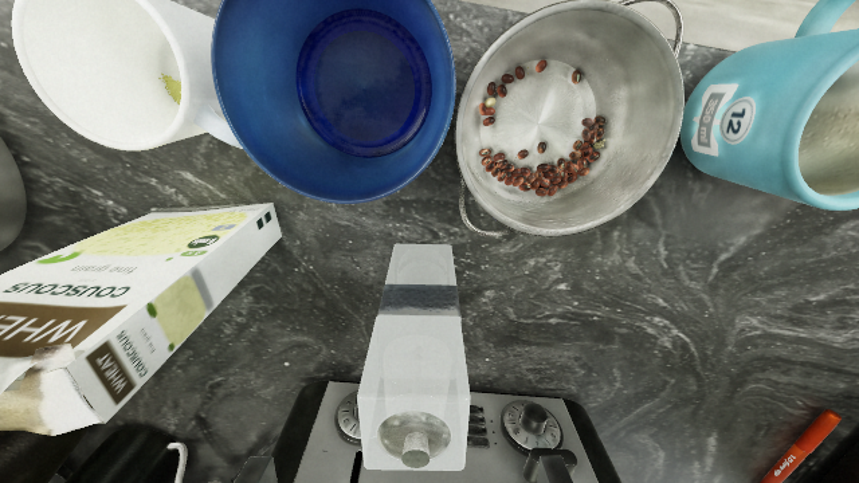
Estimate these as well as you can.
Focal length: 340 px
Which way and how far, on each of its three axes, should the hand travel to reach the silver metal pot at (640, 121)? (Unit: millimeters) -> Right by 138 mm, up by 124 mm, forward by 118 mm
Which way and how far, on each of its three axes, should the hand travel to reach pixel (552, 110)? (Unit: millimeters) -> Right by 91 mm, up by 133 mm, forward by 142 mm
Which way and how far, on each of its three axes, should the hand travel to reach pixel (373, 188)? (Unit: millimeters) -> Left by 16 mm, up by 90 mm, forward by 40 mm
Estimate how far pixel (267, 317) sits to the left or right of the gripper tips. (Unit: millimeters) -> Left by 137 mm
How far in the gripper's pointing direction does pixel (267, 317) lie beyond the fingertips? (Unit: millimeters) -> 175 mm
